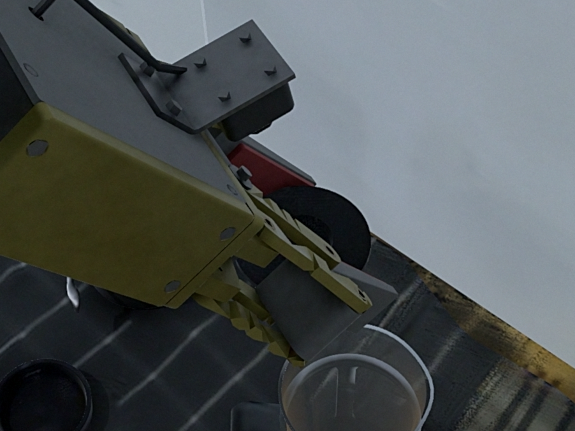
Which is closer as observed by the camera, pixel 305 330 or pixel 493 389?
pixel 305 330

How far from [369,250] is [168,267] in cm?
13.0

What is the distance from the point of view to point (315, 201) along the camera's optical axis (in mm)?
447

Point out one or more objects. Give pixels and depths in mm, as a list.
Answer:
- black round cap [39,401]: 692 mm
- glass carafe [333,410]: 638 mm

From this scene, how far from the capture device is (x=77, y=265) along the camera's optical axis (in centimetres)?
29.8

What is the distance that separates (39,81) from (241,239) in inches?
3.41

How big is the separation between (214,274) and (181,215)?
42 mm

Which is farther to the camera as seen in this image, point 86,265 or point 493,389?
point 493,389

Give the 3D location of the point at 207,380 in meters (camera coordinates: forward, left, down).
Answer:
(0.702, 0.050, 0.102)

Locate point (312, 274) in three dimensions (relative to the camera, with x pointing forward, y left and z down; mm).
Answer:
(355, -8, 19)

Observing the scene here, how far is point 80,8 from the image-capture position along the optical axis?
34.4 centimetres

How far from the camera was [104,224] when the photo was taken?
0.29 m

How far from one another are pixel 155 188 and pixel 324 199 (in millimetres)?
164

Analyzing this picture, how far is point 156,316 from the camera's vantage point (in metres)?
0.72

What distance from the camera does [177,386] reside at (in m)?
0.70

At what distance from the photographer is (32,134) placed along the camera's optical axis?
0.26 metres

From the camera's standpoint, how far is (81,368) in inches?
27.82

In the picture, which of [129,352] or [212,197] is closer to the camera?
[212,197]
